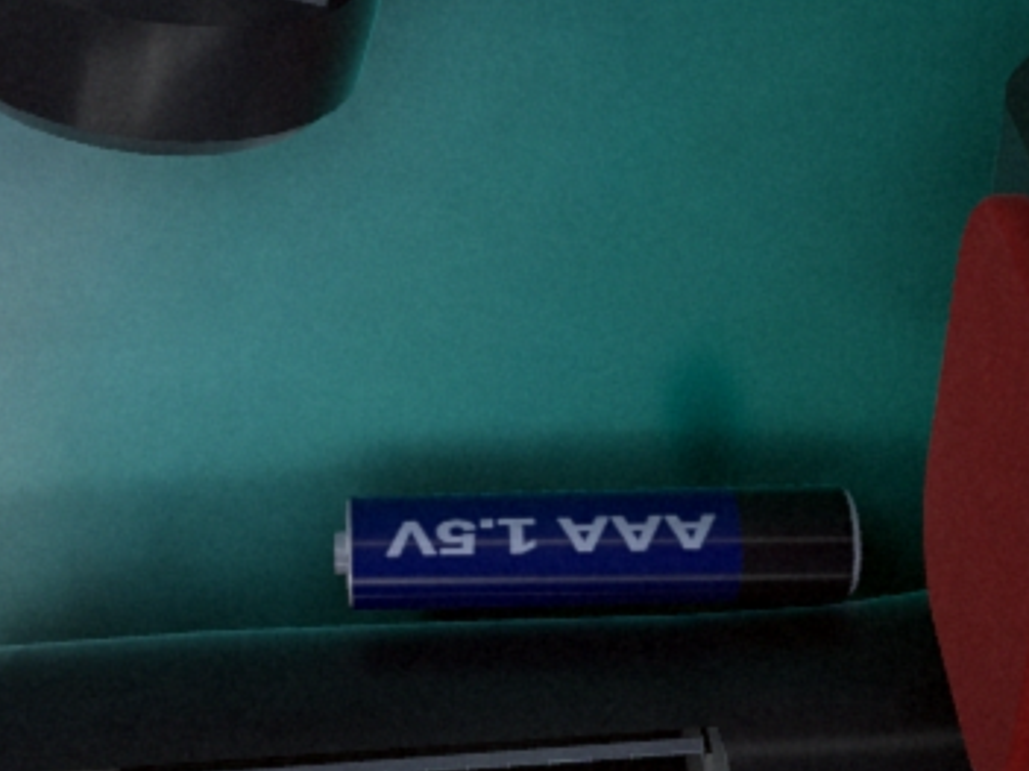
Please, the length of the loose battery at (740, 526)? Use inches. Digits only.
1.7
